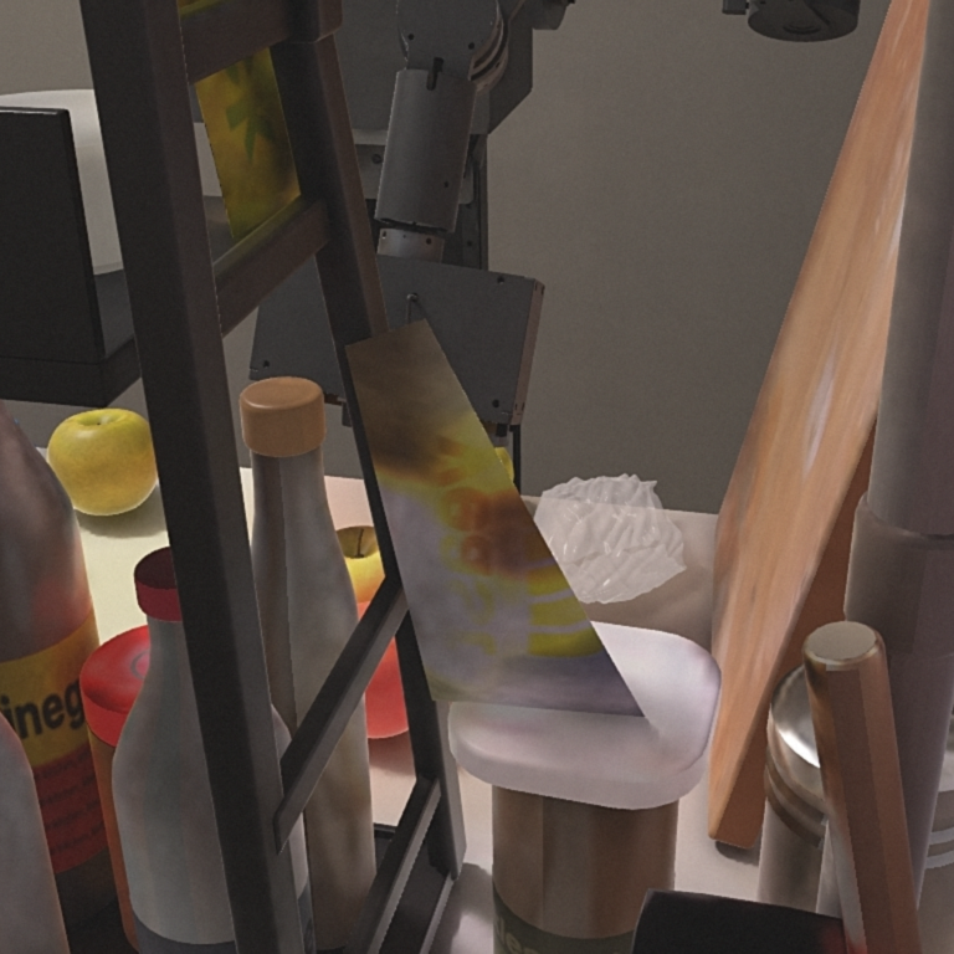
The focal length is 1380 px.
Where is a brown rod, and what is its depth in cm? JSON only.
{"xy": [847, 707], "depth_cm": 38.5}
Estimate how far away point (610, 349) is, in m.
2.04
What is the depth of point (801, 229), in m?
1.89
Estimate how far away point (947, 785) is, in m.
0.50
